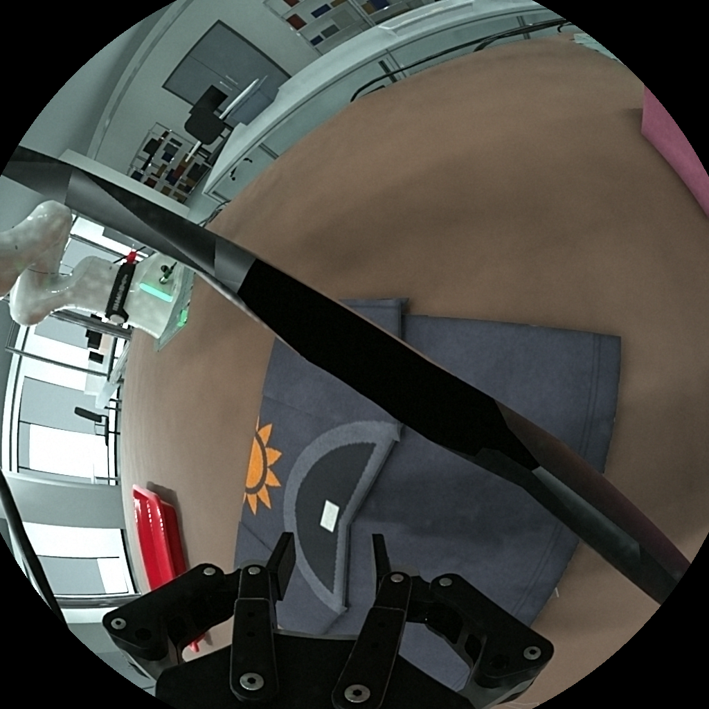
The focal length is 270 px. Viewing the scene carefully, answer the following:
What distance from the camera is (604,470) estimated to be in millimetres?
92

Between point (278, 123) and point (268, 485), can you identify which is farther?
point (278, 123)

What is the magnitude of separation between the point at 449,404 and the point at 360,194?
0.283 metres

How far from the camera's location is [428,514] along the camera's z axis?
0.465 ft

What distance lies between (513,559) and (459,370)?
0.121 metres

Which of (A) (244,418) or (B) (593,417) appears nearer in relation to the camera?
(B) (593,417)

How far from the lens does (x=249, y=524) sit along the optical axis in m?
0.221

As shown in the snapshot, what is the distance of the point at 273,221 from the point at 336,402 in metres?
0.281

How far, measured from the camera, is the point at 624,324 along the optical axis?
0.335ft

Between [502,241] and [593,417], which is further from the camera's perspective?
[502,241]

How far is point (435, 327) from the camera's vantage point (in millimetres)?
169

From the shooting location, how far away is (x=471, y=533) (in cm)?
12.4

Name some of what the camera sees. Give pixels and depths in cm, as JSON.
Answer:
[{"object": "empty red tray", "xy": [164, 543], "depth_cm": 28.7}]

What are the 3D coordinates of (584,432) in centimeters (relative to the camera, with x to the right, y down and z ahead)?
(12.1, 4.1, 10.4)

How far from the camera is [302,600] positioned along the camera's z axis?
163mm

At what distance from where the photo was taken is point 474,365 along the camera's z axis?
14.9cm

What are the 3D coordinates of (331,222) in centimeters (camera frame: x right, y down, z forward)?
(-2.3, -13.7, 26.2)

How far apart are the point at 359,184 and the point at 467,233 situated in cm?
14.5
